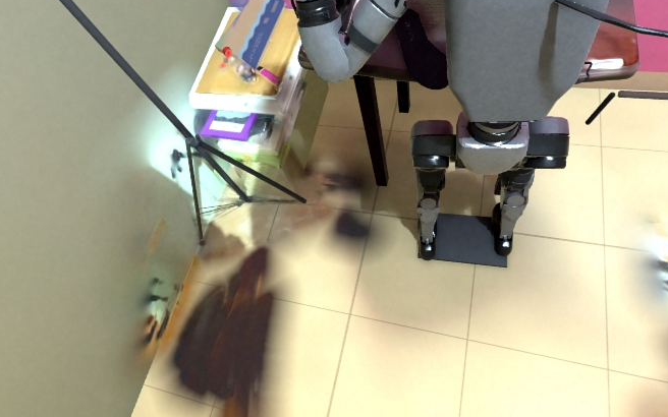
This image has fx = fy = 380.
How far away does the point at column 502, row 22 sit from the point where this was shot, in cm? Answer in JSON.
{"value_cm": 50.3}
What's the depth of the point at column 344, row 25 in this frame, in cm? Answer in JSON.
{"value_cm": 89.5}
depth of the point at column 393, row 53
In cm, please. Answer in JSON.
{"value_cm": 88.1}
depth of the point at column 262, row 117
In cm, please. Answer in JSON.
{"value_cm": 142.0}
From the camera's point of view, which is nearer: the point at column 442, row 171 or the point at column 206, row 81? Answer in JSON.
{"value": "point at column 442, row 171"}
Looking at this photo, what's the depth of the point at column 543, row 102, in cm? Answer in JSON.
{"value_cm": 59.2}
